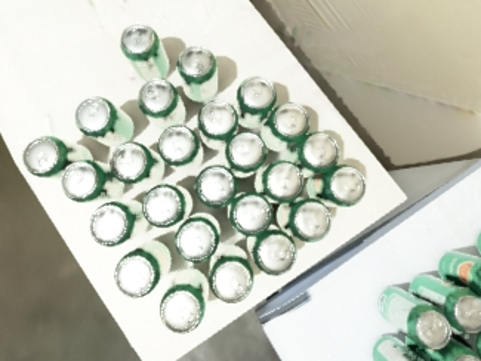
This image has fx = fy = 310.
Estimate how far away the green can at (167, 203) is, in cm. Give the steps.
Physical span ≈ 6.4 cm
Edge pixels: (167, 183), (167, 227)
Span in pixels = 227 − 183 = 44 px
Depth = focal length × physical span ÷ span in pixels = 310 × 6.4 ÷ 44 = 45.1 cm
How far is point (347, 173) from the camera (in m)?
0.473
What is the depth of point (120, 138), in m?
0.544
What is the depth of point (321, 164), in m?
0.475
